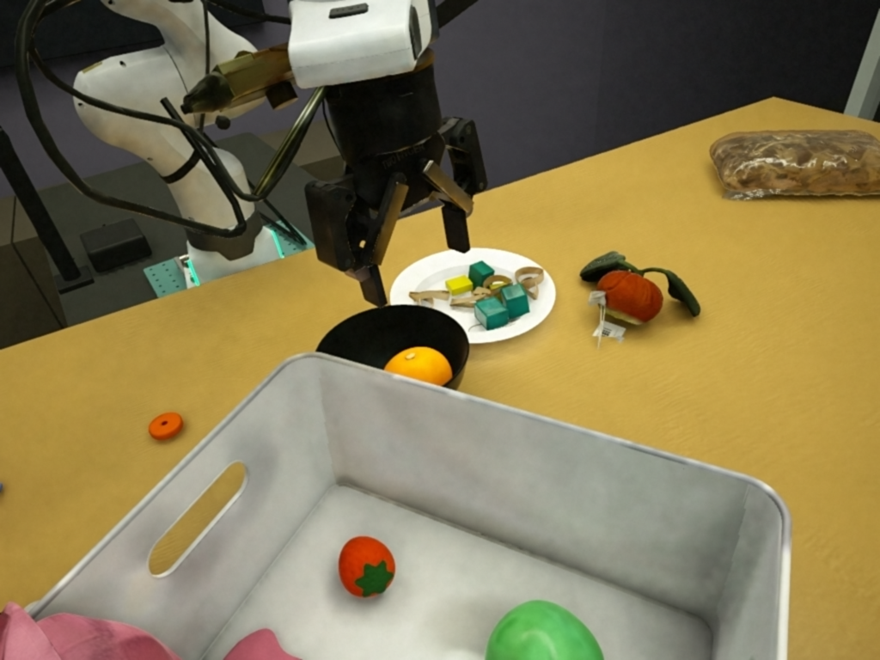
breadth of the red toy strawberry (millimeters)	46
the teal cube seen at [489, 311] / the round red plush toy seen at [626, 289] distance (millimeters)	169
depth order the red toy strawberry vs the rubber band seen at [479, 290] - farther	rubber band
